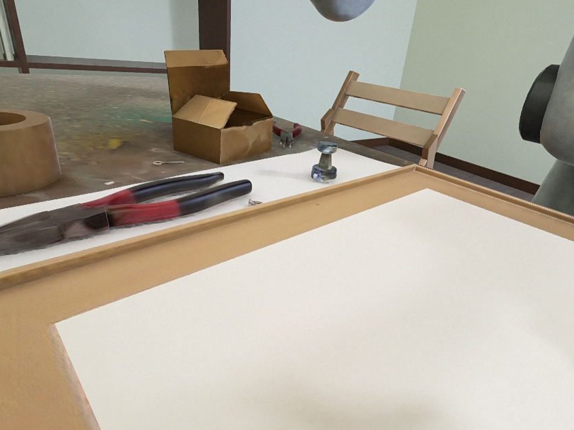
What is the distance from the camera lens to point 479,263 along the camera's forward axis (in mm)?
212

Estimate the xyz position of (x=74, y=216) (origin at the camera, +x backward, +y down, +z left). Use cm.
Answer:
(-22.9, 0.0, 13.0)

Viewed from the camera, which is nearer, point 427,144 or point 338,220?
point 338,220

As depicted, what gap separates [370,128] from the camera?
4.182ft

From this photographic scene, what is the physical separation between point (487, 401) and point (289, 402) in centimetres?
7.2

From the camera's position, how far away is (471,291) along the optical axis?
0.19 metres

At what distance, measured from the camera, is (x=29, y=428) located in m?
0.11

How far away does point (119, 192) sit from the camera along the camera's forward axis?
26.4 cm

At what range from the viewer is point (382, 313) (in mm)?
165

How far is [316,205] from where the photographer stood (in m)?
0.27

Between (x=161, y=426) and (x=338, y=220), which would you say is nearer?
(x=161, y=426)

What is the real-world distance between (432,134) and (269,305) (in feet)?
3.62

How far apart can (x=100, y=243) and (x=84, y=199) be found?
0.07m

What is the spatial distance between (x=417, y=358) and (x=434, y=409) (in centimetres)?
2.3

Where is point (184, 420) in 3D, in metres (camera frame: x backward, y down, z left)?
(-0.114, 0.064, 0.032)

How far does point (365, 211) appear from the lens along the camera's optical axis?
27.0 centimetres

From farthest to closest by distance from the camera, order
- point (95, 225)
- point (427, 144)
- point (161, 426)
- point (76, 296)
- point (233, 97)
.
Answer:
1. point (427, 144)
2. point (233, 97)
3. point (95, 225)
4. point (76, 296)
5. point (161, 426)
